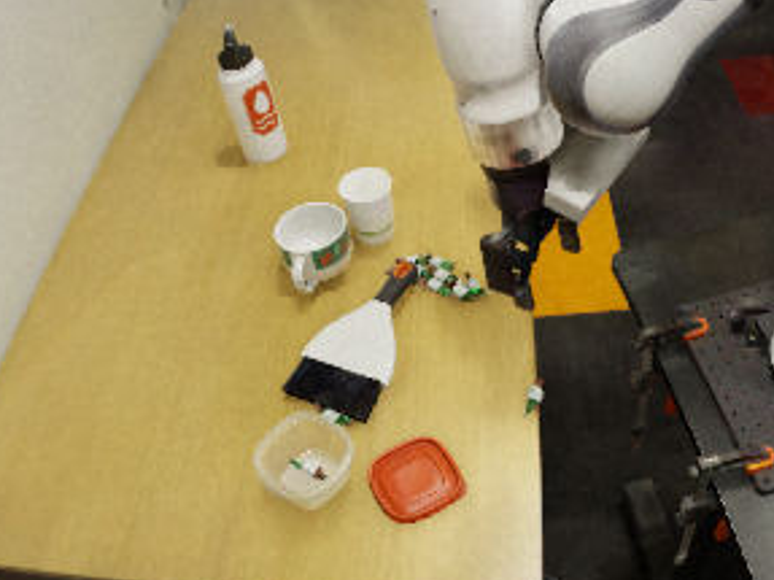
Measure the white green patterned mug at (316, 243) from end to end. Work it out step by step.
Physical size ≈ 11.2 cm
Edge pixels: (283, 260), (347, 228)
Size in pixels = √((347 − 283)² + (260 − 228)²) = 72 px
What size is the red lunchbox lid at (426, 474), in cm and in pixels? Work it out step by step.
Physical size ≈ 11.5 cm
Edge pixels: (375, 500), (455, 460)
Size in pixels = √((455 − 375)² + (500 − 460)²) = 89 px
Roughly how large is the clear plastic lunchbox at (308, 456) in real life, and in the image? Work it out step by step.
Physical size ≈ 12.3 cm
Edge pixels: (272, 493), (339, 426)
Size in pixels = √((339 − 272)² + (493 − 426)²) = 95 px
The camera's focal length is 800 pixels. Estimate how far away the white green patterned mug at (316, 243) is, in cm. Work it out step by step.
Depth = focal length × physical size / size in pixels = 800 × 11.2 / 72 = 124.4 cm
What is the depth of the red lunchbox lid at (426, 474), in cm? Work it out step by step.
Depth = focal length × physical size / size in pixels = 800 × 11.5 / 89 = 103.4 cm
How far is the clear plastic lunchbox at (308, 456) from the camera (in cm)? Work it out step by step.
Depth = focal length × physical size / size in pixels = 800 × 12.3 / 95 = 103.6 cm
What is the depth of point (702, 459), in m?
0.804
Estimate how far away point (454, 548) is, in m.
0.922
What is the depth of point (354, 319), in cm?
118.3
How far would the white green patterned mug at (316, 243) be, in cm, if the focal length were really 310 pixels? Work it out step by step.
Depth = focal length × physical size / size in pixels = 310 × 11.2 / 72 = 48.2 cm
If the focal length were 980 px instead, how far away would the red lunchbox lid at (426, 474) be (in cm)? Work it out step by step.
Depth = focal length × physical size / size in pixels = 980 × 11.5 / 89 = 126.6 cm
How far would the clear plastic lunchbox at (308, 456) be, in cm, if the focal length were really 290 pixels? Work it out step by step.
Depth = focal length × physical size / size in pixels = 290 × 12.3 / 95 = 37.5 cm
